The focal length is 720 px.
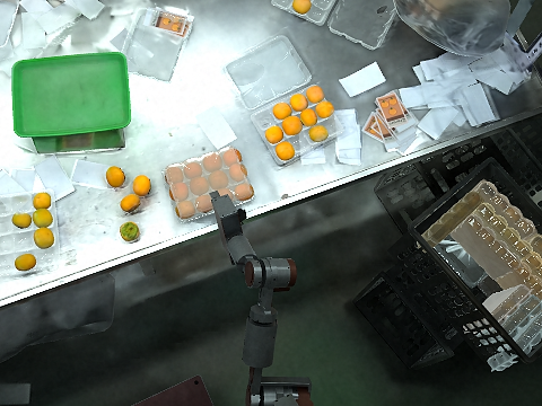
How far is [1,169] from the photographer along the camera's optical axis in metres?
1.884

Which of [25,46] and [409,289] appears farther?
[409,289]

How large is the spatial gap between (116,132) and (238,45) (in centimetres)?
44.9

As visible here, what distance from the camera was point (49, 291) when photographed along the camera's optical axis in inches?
70.87

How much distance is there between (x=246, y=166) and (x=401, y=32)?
2.045 ft

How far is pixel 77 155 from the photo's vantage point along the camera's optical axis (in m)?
1.920

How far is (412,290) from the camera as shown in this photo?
2.244 metres

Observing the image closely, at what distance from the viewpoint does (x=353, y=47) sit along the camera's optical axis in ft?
6.843

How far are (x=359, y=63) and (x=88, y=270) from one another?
3.108ft

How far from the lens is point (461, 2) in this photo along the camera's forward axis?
1.876 metres

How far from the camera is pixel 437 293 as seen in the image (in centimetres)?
211.7

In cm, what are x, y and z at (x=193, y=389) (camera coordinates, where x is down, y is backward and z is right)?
(58.3, -225.1, -24.1)

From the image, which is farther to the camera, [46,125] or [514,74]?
[514,74]

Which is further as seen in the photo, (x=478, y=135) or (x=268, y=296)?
(x=478, y=135)

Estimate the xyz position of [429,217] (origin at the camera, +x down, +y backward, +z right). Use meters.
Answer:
(0.044, -2.274, 0.499)

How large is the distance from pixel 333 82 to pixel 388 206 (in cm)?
87.1

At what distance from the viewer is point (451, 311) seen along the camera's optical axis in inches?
83.50
